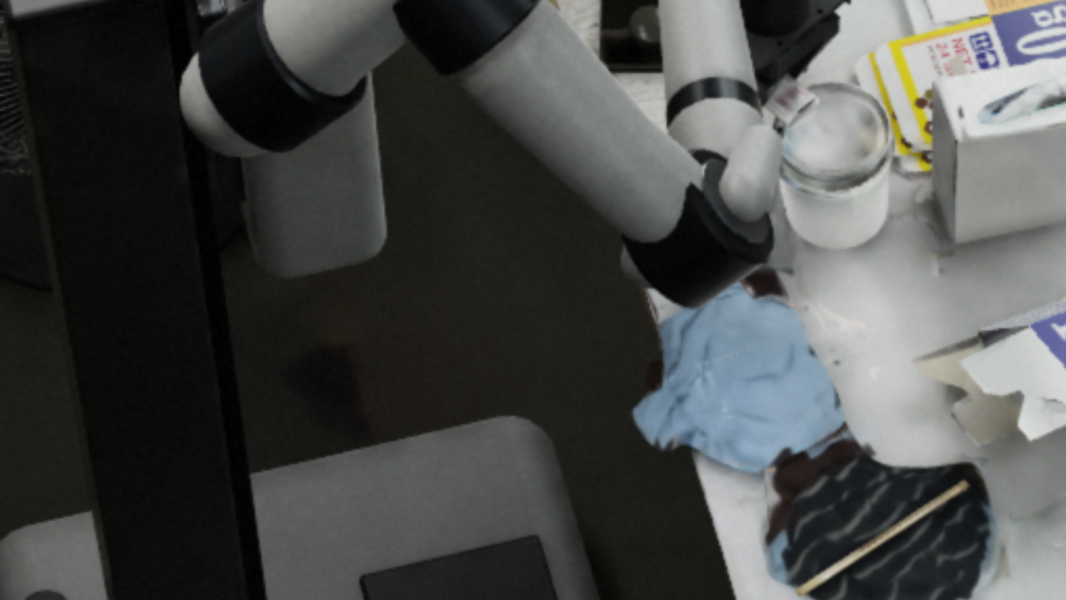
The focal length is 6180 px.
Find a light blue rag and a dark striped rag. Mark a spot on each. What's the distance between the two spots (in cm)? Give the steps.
Light blue rag: pixel (711, 366), depth: about 440.6 cm
Dark striped rag: pixel (853, 492), depth: about 435.9 cm
Gap in the image plane: about 13.3 cm
Depth gap = 440.6 - 435.9 = 4.7 cm
Total distance = sqrt(gap in the image plane^2 + depth gap^2) = sqrt(13.3^2 + 4.7^2) = 14.1 cm
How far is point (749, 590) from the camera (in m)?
4.318
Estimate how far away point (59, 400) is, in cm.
531.8
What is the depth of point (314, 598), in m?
4.967
